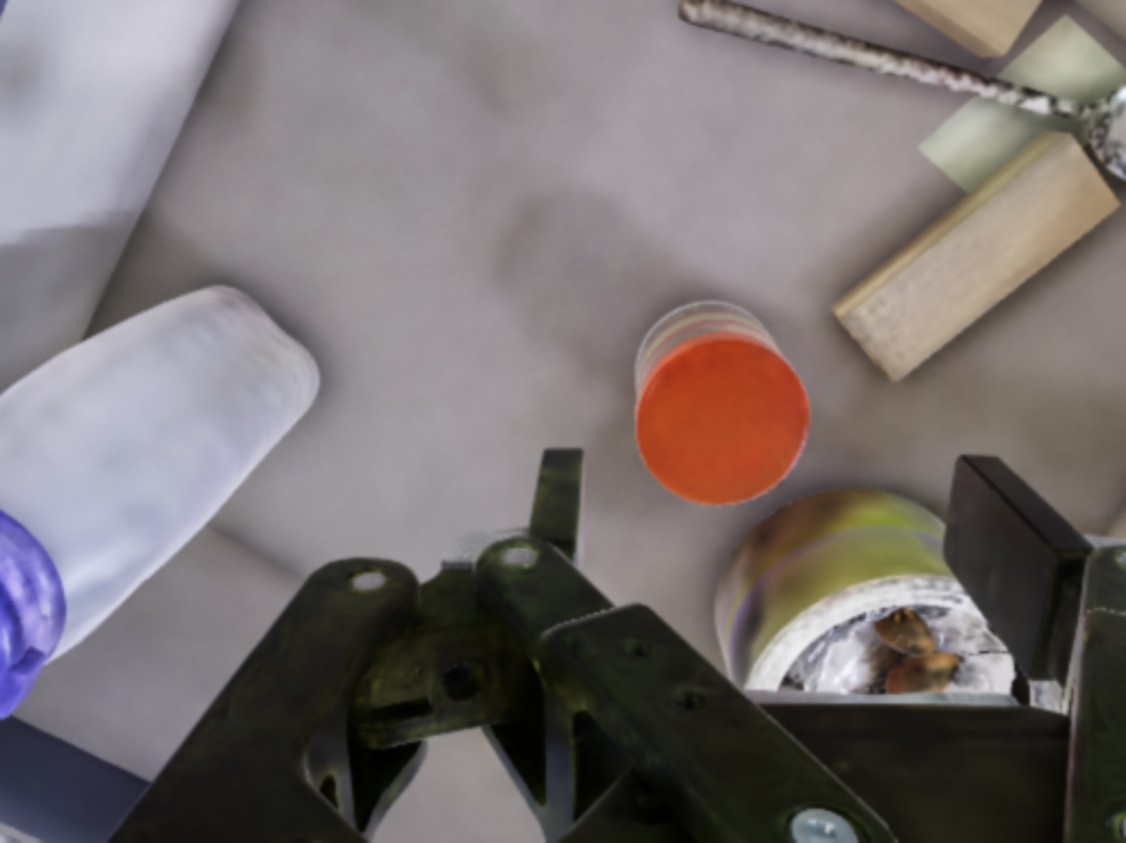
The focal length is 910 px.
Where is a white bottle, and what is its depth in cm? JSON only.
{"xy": [62, 435], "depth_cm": 16.6}
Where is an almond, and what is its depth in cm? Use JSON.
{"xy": [905, 633], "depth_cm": 25.0}
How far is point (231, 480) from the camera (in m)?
0.197
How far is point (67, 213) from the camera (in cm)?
21.6
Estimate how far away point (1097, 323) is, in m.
0.270
